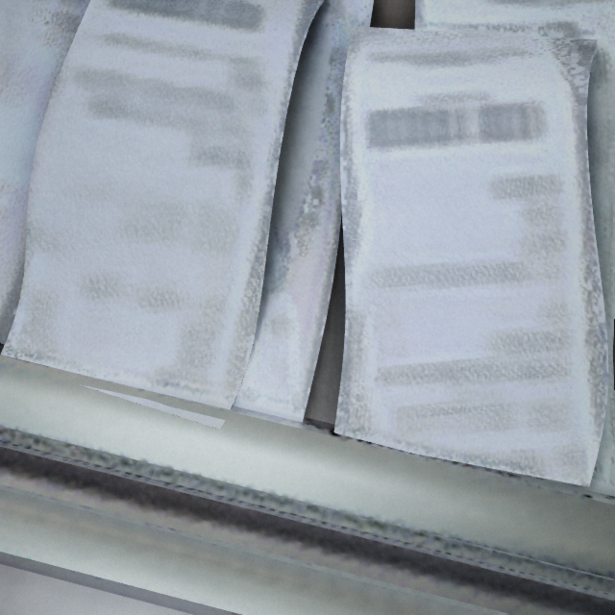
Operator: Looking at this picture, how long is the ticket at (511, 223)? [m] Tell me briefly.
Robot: In the real world, the longest dimension of the ticket at (511, 223) is about 0.108 metres.
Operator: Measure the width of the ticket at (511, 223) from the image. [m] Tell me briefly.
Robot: The ticket at (511, 223) measures 0.061 metres across.
